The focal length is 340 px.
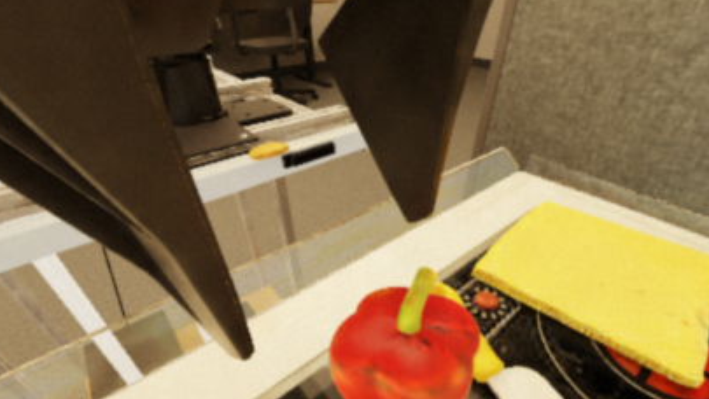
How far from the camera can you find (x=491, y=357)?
0.137 meters

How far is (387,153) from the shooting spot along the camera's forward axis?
125 mm

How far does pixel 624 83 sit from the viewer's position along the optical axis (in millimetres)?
352

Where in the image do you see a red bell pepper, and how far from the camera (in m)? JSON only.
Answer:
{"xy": [407, 392], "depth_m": 0.088}

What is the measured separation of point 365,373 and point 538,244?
6.43 inches

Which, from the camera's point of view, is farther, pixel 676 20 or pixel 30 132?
pixel 676 20

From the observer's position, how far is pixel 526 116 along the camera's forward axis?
17.49 inches

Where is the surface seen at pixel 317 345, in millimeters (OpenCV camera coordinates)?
(-17, 74, 164)

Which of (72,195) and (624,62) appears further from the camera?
(624,62)

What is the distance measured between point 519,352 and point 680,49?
35.4cm

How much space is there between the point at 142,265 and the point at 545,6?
1.579ft

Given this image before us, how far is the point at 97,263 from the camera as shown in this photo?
1.283 meters

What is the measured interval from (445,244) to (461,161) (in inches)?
70.59

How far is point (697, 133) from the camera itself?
0.313m

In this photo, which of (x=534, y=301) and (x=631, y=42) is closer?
(x=534, y=301)

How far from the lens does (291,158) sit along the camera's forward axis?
0.288 m

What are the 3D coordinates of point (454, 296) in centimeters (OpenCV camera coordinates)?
(5.3, 5.0, 16.6)

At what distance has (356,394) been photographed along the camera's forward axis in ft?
0.318
